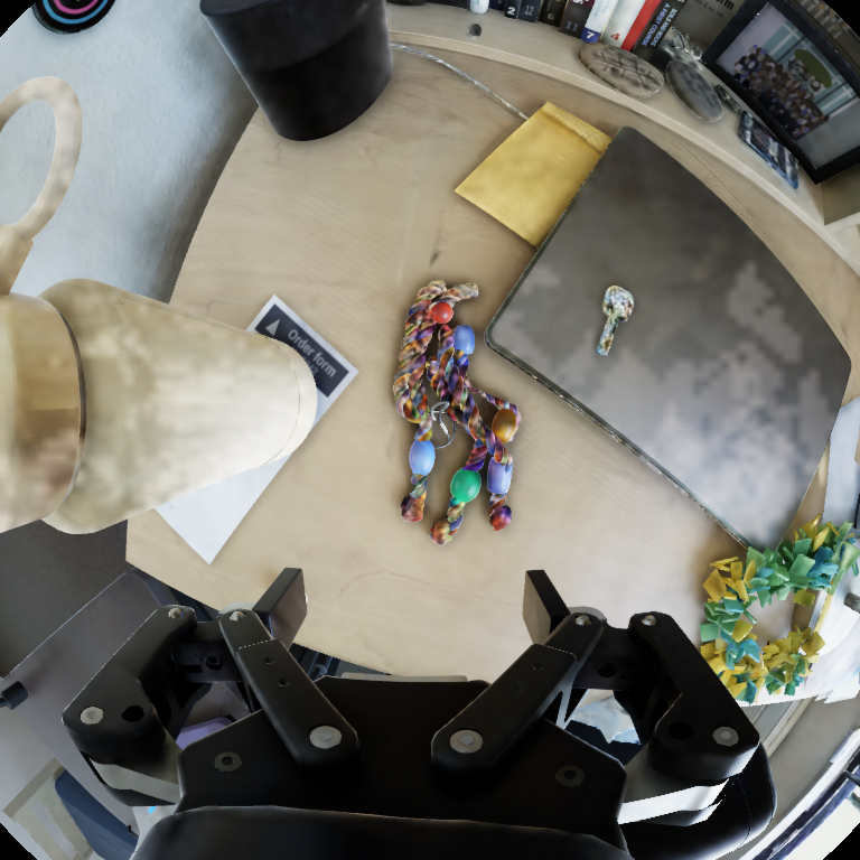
claw tip to the yellow envelope distance (cm) ... 30.1
claw tip to the dark grey laptop @ (x=675, y=388) distance (cm) ... 24.1
lateral correction for the grey-brown oval disc @ (x=641, y=85) (cm; positive means right) ... 20.5
the spot at (x=726, y=222) fingertip range (cm) ... 37.6
the spot at (x=660, y=179) distance from fingertips (cm) ... 34.9
Fingers up or down in cam image for the grey-brown oval disc @ (x=641, y=85) ... up
fingers to the spot at (x=641, y=502) forward along the gripper's axis (cm) ... 13.5
